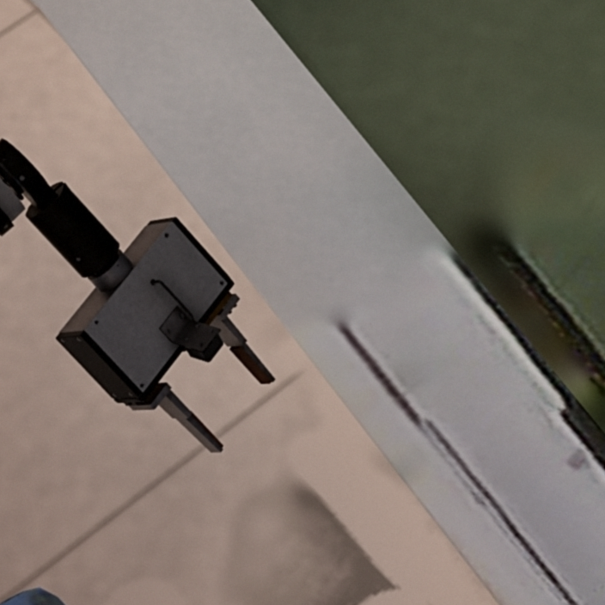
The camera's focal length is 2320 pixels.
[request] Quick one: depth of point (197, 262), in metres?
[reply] It's 2.01 m away.
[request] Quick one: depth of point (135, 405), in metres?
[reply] It's 2.00 m away.
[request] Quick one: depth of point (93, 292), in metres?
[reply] It's 2.00 m away.
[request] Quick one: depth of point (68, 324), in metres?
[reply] It's 1.98 m away.
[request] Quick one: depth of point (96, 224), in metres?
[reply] It's 1.96 m away.
